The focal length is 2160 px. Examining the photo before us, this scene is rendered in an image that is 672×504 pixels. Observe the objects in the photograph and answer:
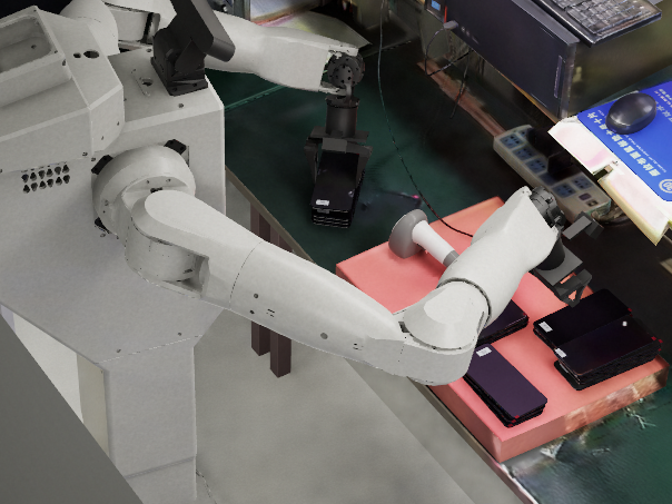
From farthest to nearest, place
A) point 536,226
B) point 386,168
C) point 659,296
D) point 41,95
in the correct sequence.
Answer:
point 386,168, point 659,296, point 536,226, point 41,95

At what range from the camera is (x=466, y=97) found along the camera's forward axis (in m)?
4.318

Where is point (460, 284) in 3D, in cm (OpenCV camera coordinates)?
(18.4, 4.8, 319.6)

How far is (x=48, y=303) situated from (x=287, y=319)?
46.2 centimetres

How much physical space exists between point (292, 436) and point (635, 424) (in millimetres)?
1170

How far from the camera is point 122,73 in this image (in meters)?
3.293

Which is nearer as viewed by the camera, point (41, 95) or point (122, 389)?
point (41, 95)

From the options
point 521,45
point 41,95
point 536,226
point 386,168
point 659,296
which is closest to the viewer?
point 41,95

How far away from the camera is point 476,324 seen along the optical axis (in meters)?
3.137

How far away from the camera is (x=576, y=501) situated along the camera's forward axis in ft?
11.581

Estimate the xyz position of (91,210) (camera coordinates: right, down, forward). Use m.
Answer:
(-0.371, -0.063, 3.278)

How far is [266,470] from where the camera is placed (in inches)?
180.47

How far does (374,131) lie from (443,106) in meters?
0.162

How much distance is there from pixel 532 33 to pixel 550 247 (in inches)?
15.79

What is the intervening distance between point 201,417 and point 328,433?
0.279 metres

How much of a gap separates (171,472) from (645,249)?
0.971 meters

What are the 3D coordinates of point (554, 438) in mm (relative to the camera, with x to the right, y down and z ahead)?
(368, 314, 3631)

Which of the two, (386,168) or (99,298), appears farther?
(386,168)

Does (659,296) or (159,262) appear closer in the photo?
(159,262)

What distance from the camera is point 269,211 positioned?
4.047 m

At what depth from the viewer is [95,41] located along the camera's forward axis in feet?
10.606

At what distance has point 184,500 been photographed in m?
3.812

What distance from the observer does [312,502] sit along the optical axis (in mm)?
4520
